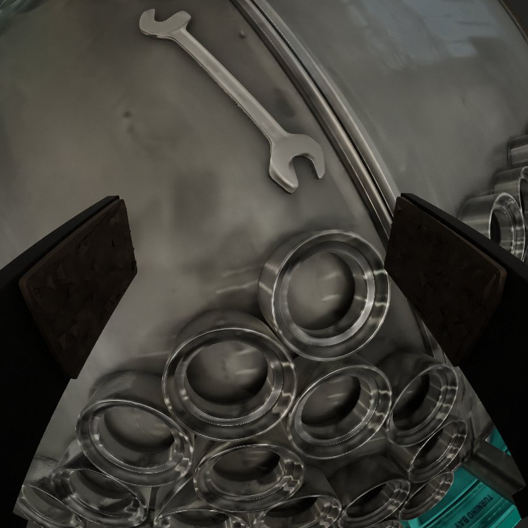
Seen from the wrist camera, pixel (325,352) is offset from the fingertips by 38 millimetres right.
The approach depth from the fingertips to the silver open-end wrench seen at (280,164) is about 106 millimetres.
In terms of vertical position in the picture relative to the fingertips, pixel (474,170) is further up.
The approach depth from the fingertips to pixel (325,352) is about 34 millimetres.
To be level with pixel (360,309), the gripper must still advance 54 millimetres.
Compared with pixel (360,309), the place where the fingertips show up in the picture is higher.
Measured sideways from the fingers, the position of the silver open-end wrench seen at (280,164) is 16 millimetres right.
